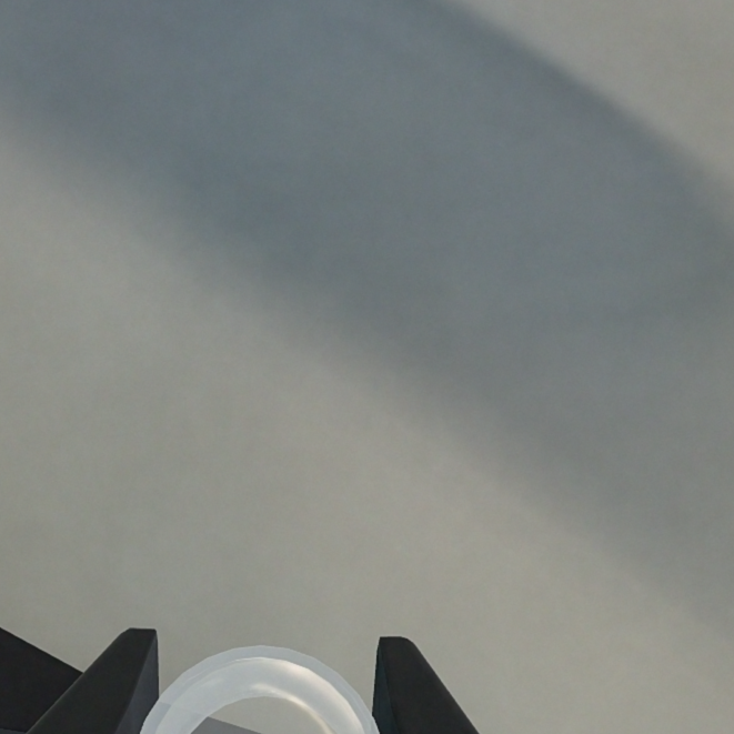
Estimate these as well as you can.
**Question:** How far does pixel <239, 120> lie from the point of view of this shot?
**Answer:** 30.8cm

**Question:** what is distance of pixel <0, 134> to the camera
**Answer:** 30.1cm

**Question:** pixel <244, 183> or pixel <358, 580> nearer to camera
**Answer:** pixel <358, 580>

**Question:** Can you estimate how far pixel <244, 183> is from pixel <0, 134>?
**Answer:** 6.5cm

